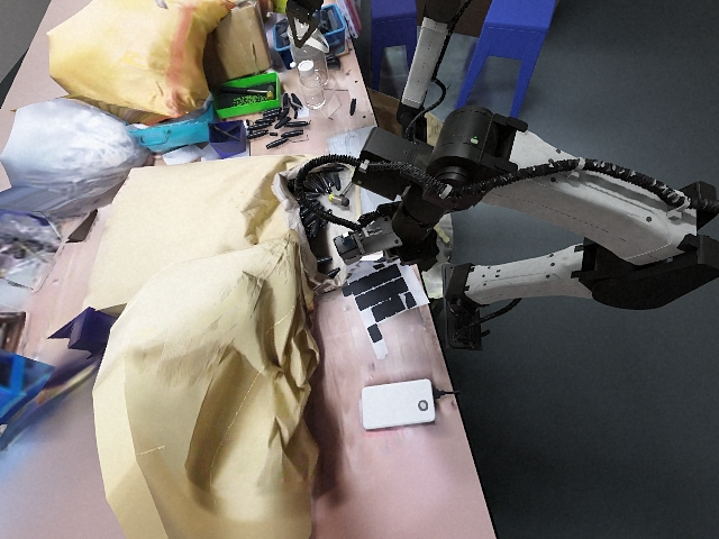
How far is the blue stool near (517, 21) from me, looking through this camera? Measure in cm.
Maybe 135.0 centimetres.
Determine whether the white sheet near (387, 285) is positioned at a distance of less than 90 centimetres from the camera.
yes
camera to the large beige sack near (166, 458) distance pls
Measure in cm.
Approximately 41.6 centimetres.
Estimate the distance that separates the white power bank near (385, 407) and the blue stool near (517, 21). Measure in cm.
It's about 180.2 centimetres.
Find the depth of point (311, 492). Measure in cm.
It's 56.4 centimetres away.
What depth would a depth sensor at the camera report for the white power bank near (385, 407)? Measure in cm.
59.3 centimetres.
